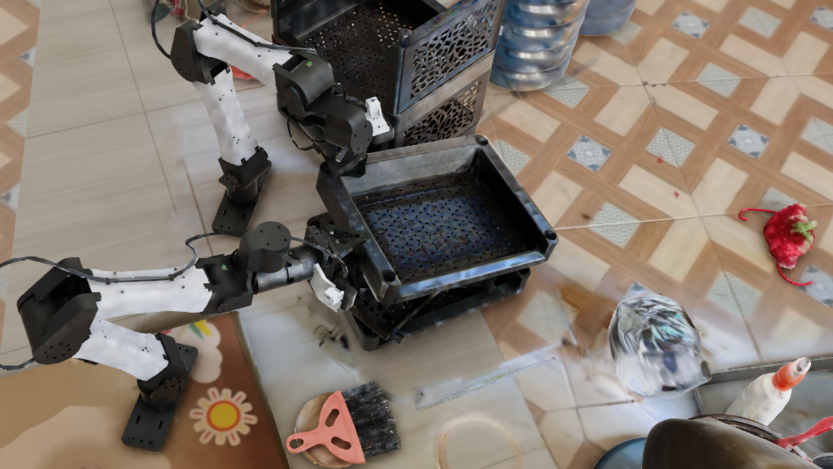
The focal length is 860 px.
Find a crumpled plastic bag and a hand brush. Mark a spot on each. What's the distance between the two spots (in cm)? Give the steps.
Crumpled plastic bag: pixel (644, 333), depth ≈ 154.4 cm
Hand brush: pixel (309, 439), depth ≈ 148.7 cm
Gap across the image ≈ 62.1 cm
Depth gap = 154.4 - 148.7 = 5.7 cm
Total distance = sqrt(gap across the image^2 + depth gap^2) = sqrt(62.1^2 + 5.7^2) = 62.4 cm
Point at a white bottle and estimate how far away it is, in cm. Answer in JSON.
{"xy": [766, 393], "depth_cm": 146.0}
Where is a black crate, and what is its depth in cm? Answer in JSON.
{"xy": [468, 159], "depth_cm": 169.3}
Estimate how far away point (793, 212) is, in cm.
185.2
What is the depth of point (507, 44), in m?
1.927
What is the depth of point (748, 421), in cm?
133.4
